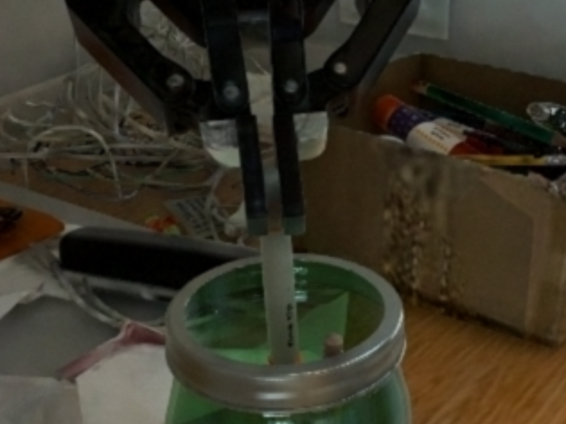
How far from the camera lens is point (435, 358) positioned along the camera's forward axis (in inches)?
25.55

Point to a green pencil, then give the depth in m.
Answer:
[441, 94], 0.836 m

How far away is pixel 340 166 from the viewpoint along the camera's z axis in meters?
0.707

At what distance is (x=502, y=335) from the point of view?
66.9 cm

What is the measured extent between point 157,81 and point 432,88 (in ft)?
1.704

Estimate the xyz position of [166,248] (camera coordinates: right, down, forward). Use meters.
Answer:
(-0.076, 0.024, 0.687)

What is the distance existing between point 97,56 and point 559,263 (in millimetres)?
353

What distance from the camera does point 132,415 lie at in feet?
1.869

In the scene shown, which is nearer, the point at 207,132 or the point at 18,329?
the point at 207,132

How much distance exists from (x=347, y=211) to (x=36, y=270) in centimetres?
21.6

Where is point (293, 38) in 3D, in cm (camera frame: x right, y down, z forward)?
(0.4, -6.0, 36.1)

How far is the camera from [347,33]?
1.054 meters

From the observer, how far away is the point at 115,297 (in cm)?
70.5

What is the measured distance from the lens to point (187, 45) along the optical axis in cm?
107.2

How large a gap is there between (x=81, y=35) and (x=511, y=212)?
0.342 m

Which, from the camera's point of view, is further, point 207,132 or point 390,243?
point 390,243

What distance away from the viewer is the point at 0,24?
0.930 metres
